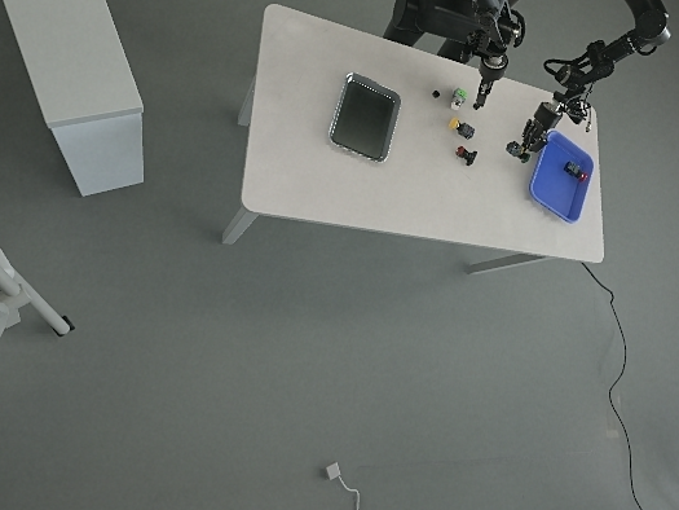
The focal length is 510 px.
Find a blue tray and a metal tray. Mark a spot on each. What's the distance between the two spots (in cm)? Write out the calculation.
Blue tray: pixel (559, 148), depth ≈ 179.1 cm
Metal tray: pixel (358, 114), depth ≈ 146.1 cm
Difference across the image ≈ 66.8 cm
Depth difference = 179.1 - 146.1 = 33.0 cm
Distance = √(difference across the image² + depth difference²) = √(66.8² + 33.0²) = 74.5 cm
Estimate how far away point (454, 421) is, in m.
2.208
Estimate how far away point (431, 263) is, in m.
2.319
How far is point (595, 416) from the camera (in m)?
2.561
